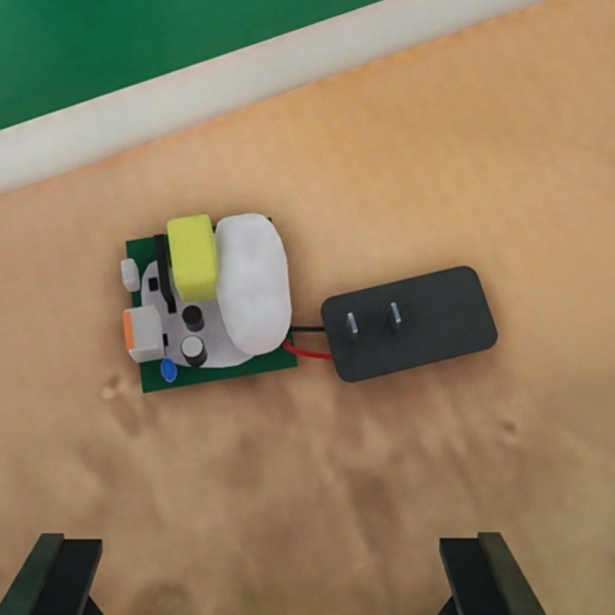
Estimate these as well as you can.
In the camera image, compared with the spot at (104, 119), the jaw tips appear lower.
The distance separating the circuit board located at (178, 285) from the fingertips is 93 millimetres.
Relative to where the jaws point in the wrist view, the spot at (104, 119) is 76 millimetres up.
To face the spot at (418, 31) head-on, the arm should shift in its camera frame up.
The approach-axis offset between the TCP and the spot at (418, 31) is 157 millimetres.
